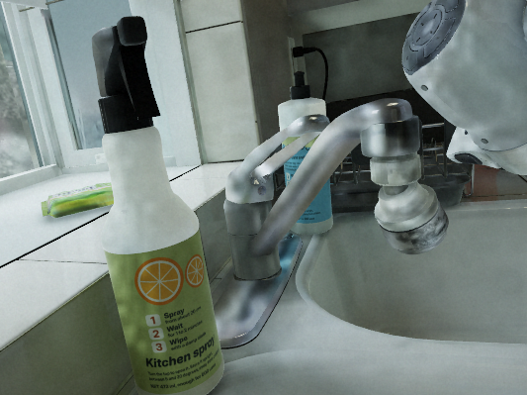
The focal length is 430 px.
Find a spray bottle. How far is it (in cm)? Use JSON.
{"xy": [176, 342], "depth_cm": 28.4}
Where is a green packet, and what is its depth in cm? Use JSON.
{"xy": [85, 203], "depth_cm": 52.0}
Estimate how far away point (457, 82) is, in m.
0.350
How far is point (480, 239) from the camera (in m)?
0.613
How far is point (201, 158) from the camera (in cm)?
76.5
